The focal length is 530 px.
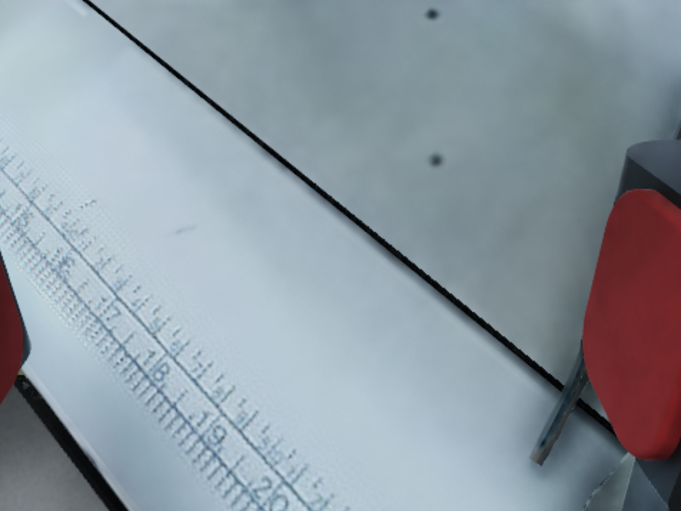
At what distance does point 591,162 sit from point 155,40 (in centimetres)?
15.4

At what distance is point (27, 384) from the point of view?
56.0 cm

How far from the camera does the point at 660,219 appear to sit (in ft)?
0.224

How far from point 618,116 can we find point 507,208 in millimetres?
42

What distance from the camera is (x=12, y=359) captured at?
9.0cm

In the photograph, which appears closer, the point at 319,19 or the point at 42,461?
the point at 319,19

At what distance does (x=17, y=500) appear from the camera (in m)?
0.504

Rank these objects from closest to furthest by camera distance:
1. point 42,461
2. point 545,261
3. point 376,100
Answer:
point 545,261
point 376,100
point 42,461

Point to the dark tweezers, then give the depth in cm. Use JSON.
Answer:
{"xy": [567, 407], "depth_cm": 12.7}

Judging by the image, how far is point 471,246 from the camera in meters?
0.151

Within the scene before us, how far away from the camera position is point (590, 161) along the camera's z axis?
15.2 centimetres

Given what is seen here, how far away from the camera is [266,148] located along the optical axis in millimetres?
176

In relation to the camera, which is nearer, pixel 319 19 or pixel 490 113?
pixel 490 113

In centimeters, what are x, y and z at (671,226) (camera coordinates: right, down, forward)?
(4.1, -0.4, 6.5)

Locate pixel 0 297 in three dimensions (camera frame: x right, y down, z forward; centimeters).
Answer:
(-5.6, 0.7, 8.8)

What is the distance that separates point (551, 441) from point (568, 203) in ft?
0.213

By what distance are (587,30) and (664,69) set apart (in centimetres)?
2.5

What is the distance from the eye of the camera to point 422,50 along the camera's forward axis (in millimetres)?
172
